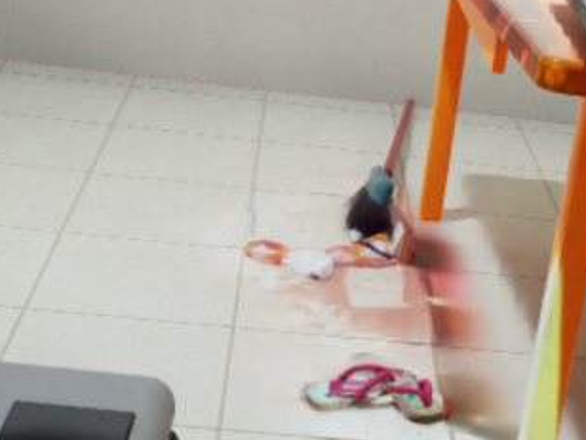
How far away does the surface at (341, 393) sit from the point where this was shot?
approx. 216 cm

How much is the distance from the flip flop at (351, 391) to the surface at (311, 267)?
approx. 51 cm

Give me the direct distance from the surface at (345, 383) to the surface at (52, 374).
approx. 58 cm

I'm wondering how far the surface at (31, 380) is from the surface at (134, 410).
approx. 15 cm

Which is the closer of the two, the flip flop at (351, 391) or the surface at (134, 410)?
the surface at (134, 410)

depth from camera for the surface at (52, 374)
approx. 177 cm

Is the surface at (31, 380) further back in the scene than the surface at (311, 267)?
no

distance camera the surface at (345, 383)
approx. 219 cm

